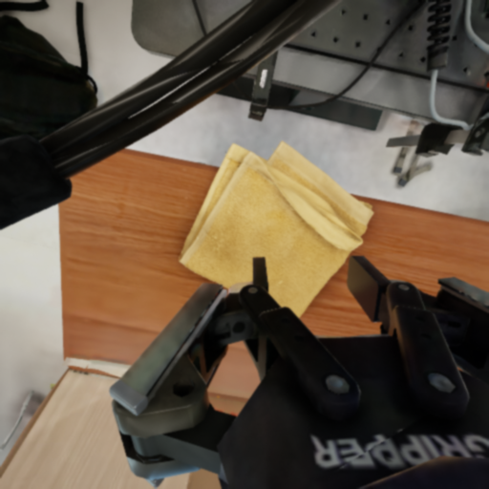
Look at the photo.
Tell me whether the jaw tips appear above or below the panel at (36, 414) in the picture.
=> In the picture, the jaw tips are above the panel at (36, 414).
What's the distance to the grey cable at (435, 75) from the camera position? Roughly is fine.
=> The grey cable at (435, 75) sits 28 centimetres from the camera.
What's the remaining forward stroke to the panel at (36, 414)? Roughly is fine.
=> The approach-axis offset between the TCP and the panel at (36, 414) is 11 centimetres.
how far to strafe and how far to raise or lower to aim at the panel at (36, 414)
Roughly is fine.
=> To center the panel at (36, 414) on the tool axis, the gripper moves 32 centimetres left and 28 centimetres down.
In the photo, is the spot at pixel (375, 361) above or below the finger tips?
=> The spot at pixel (375, 361) appears below the finger tips in the photo.
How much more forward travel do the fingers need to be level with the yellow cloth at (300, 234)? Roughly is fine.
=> Projected onto the approach axis, the distance from the fingertips to the yellow cloth comes to 15 centimetres.
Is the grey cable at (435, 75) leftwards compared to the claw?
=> no
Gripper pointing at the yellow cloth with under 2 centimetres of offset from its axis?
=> no
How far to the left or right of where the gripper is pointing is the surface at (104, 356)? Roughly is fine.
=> The off-center distance of the surface at (104, 356) from the gripper centerline is 25 centimetres left.
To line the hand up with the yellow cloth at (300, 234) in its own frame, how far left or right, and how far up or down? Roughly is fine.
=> To line the gripper up with the yellow cloth at (300, 234) in its own frame, it should move 3 centimetres right and 3 centimetres down.
